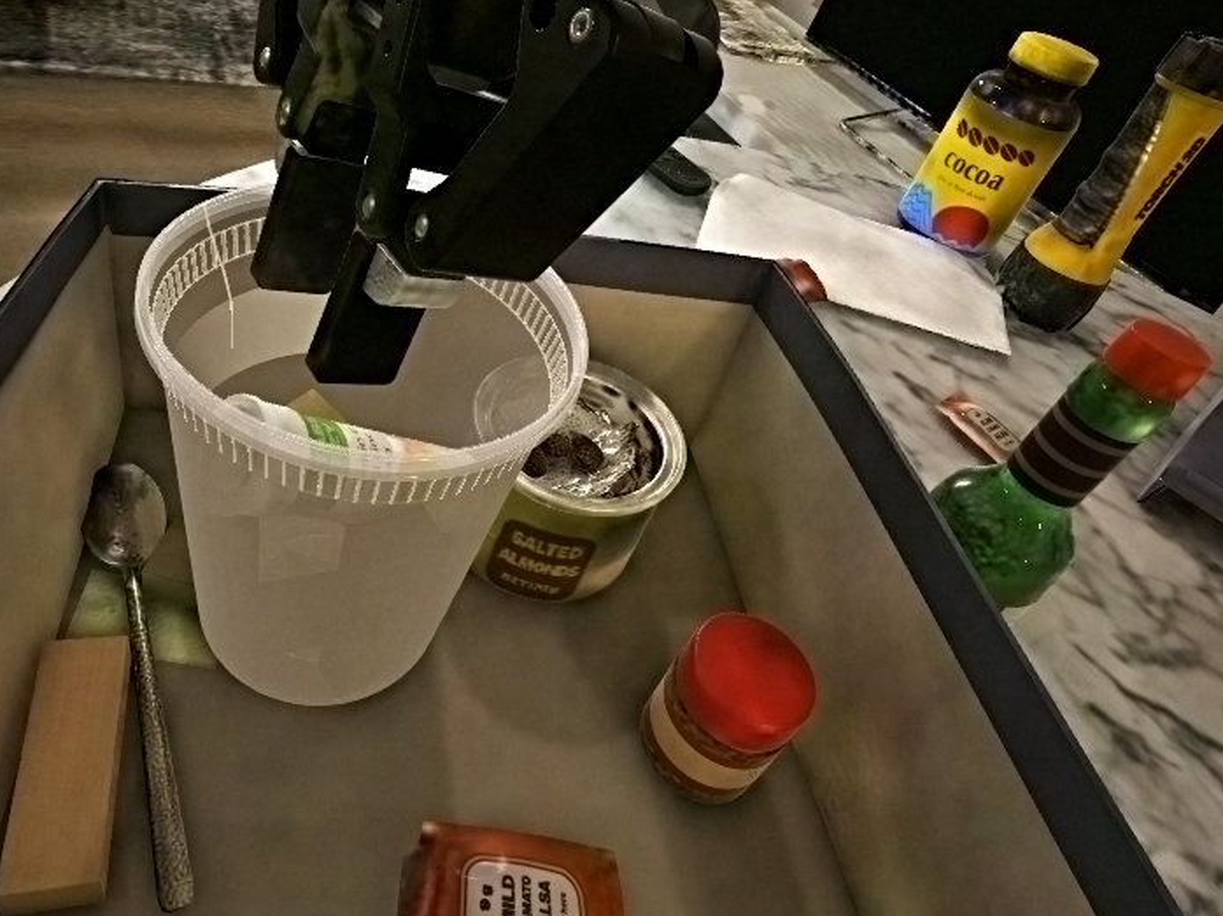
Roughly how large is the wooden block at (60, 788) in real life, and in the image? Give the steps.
Physical span ≈ 7.6 cm
Edges: (47, 910), (77, 639)
Span in the image = √((77 − 47)² + (910 − 639)²) = 273 px
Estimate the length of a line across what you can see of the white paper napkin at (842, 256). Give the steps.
Physical span ≈ 22.4 cm
Edges: (707, 208), (1003, 313)
Span in the image = √((1003 − 707)² + (313 − 208)²) = 314 px
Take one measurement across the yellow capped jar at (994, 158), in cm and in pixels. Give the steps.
Physical span ≈ 8.1 cm
Edges: (944, 129), (1038, 184)
Span in the image = √((1038 − 944)² + (184 − 129)²) = 109 px
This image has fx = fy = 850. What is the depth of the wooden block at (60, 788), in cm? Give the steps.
Depth = focal length × physical span / span in the image = 850 × 7.6 / 273 = 23.7 cm
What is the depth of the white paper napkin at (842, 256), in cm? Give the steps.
Depth = focal length × physical span / span in the image = 850 × 22.4 / 314 = 60.6 cm
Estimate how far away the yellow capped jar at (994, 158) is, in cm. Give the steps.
Depth = focal length × physical span / span in the image = 850 × 8.1 / 109 = 63.2 cm
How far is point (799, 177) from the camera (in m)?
0.741
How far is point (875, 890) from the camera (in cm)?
27.3
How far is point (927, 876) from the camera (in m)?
0.253
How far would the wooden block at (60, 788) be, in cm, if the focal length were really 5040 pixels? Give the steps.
Depth = focal length × physical span / span in the image = 5040 × 7.6 / 273 = 140.3 cm
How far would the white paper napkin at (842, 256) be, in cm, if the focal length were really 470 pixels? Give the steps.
Depth = focal length × physical span / span in the image = 470 × 22.4 / 314 = 33.5 cm
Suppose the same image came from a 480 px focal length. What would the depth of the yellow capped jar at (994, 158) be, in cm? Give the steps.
Depth = focal length × physical span / span in the image = 480 × 8.1 / 109 = 35.7 cm
